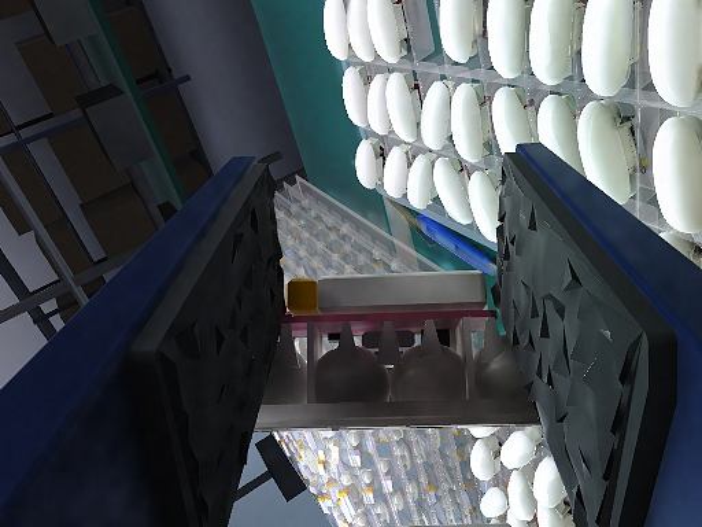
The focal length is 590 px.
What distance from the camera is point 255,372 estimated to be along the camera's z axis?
7.0cm

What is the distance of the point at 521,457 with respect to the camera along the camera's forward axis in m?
0.48

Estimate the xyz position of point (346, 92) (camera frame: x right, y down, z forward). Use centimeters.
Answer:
(-0.5, -16.5, 57.2)

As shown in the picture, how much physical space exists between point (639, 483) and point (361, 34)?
0.51 meters

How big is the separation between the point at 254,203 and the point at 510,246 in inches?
1.39

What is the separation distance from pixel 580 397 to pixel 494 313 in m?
0.04

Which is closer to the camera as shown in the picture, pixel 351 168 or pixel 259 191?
pixel 259 191

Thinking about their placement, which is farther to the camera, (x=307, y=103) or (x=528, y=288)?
(x=307, y=103)

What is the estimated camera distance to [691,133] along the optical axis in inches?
11.36

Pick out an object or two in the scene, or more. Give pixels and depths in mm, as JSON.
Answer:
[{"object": "finished case", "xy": [613, 36], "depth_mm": 295}]

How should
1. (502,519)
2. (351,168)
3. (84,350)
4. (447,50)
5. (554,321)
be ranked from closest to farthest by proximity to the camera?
(84,350) < (554,321) < (447,50) < (502,519) < (351,168)

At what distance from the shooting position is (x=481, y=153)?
0.45 metres

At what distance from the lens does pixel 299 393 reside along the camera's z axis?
0.09 m

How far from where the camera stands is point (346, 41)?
0.55m

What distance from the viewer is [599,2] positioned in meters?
0.29

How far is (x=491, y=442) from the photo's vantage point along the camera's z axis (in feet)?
1.81

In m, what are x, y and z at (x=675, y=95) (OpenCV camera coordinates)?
(0.151, -0.078, 0.277)
